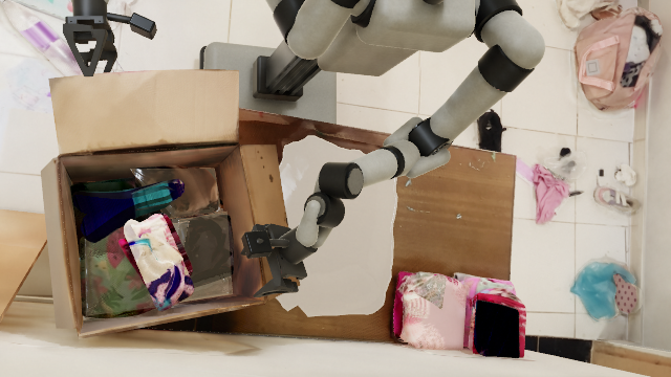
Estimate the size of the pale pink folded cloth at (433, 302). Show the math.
Actual size ≈ 19.9 cm
Edges: (431, 349), (435, 273)
Size in pixels = sqrt((435 - 431)^2 + (349 - 273)^2) = 76 px
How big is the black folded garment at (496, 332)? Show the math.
Actual size ≈ 13.5 cm
Edges: (496, 303), (496, 357)
Size in pixels = 357 - 303 = 54 px
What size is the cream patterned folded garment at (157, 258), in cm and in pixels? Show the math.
Actual size ≈ 17.2 cm
Edges: (142, 221), (177, 303)
Size in pixels = sqrt((177 - 142)^2 + (303 - 221)^2) = 89 px
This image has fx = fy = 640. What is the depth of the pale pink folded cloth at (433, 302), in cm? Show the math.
Depth = focal length * actual size / size in pixels = 640 * 19.9 / 76 = 167.6 cm
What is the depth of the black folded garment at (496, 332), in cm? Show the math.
Depth = focal length * actual size / size in pixels = 640 * 13.5 / 54 = 160.0 cm
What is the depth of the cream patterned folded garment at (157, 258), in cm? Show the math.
Depth = focal length * actual size / size in pixels = 640 * 17.2 / 89 = 123.7 cm
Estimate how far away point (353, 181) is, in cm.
109.9
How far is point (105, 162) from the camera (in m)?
1.245
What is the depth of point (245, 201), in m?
1.264
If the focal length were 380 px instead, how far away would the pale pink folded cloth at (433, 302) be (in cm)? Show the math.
Depth = focal length * actual size / size in pixels = 380 * 19.9 / 76 = 99.5 cm
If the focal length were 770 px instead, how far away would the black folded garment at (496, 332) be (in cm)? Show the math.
Depth = focal length * actual size / size in pixels = 770 * 13.5 / 54 = 192.5 cm
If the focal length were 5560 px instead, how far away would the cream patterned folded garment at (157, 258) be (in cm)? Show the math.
Depth = focal length * actual size / size in pixels = 5560 * 17.2 / 89 = 1074.5 cm
